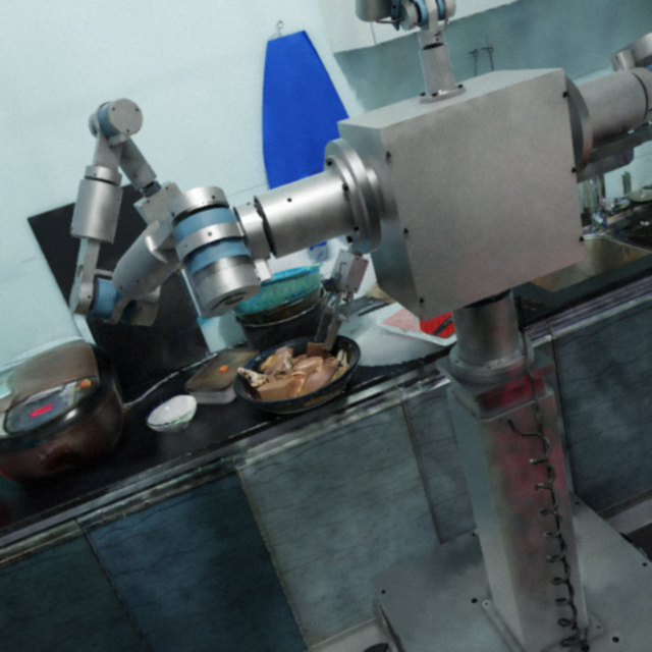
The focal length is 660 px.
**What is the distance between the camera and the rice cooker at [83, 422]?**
Depth: 4.5ft.

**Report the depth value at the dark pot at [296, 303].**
Close to 5.2ft.

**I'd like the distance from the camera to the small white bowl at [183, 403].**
I'd say 5.0ft.

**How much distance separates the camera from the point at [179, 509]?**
4.7ft, roughly.

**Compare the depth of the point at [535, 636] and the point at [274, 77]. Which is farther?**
I think the point at [274, 77].

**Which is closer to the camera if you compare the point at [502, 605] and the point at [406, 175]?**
It's the point at [406, 175].

